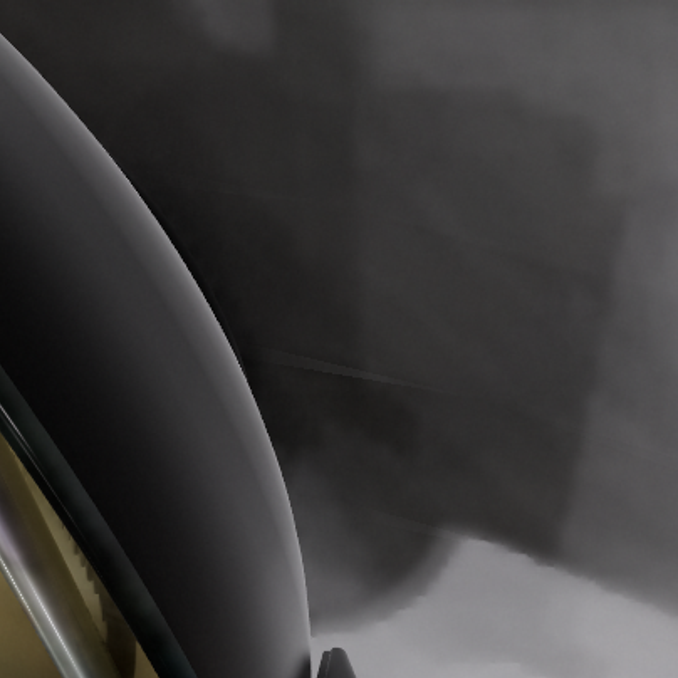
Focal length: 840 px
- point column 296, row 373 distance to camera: 144 millimetres
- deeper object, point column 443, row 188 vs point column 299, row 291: point column 299, row 291
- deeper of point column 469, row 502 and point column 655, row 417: point column 469, row 502
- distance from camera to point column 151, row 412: 66 millimetres
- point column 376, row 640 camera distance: 171 millimetres
